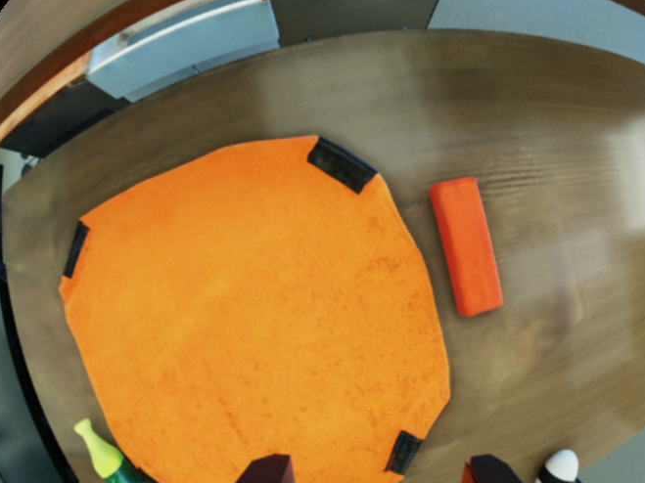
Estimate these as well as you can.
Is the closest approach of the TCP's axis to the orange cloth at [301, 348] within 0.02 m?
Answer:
no
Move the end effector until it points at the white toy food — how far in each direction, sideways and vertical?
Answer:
right 0.155 m, down 0.136 m
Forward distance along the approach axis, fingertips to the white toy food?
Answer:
approximately 0.089 m
